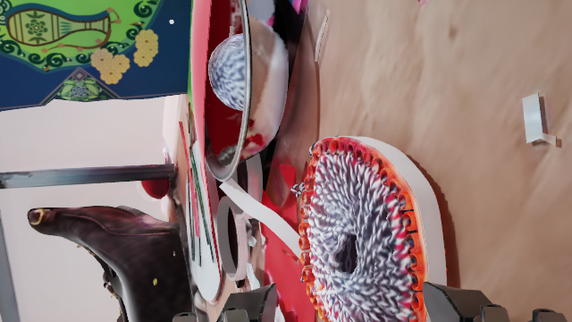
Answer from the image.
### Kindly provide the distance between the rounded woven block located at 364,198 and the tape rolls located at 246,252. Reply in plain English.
Going straight from the rounded woven block located at 364,198 to the tape rolls located at 246,252 covers 257 mm.

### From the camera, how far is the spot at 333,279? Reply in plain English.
The distance between the lens and the spot at 333,279 is 314 mm.

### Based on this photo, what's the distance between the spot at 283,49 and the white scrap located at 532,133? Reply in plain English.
The segment joining the spot at 283,49 and the white scrap located at 532,133 has a length of 221 mm.

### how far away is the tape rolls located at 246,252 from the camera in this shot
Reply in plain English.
From the lens, the tape rolls located at 246,252 is about 522 mm away.

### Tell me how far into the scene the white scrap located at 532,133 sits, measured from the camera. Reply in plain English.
The white scrap located at 532,133 appears at a camera distance of 206 mm.

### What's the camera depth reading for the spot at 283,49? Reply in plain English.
The depth of the spot at 283,49 is 397 mm.

